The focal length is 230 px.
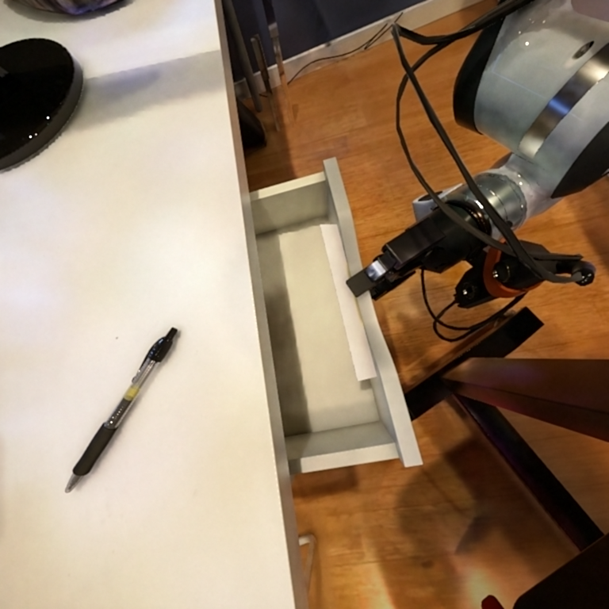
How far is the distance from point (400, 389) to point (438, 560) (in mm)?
927

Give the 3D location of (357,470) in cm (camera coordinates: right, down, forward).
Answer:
(18.1, 56.9, 79.5)

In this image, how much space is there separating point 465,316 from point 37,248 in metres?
1.064

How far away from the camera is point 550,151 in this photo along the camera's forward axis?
0.219 metres

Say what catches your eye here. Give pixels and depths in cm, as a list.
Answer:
- black pen (155, 352): 18.5 cm

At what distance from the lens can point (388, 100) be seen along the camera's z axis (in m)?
1.100

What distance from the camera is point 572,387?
0.309 m

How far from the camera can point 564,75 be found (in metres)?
0.196

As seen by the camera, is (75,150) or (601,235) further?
(601,235)

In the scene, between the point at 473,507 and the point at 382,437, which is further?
the point at 473,507

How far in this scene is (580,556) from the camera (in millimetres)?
154

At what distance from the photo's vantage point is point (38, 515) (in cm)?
18.3

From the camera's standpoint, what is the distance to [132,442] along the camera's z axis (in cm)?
18.4

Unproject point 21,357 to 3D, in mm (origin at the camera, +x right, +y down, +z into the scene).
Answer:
(-265, 49, 217)

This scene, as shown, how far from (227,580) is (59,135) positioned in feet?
1.538

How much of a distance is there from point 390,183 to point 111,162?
1.022 m

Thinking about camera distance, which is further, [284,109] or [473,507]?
[284,109]

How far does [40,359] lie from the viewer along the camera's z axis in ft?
0.699
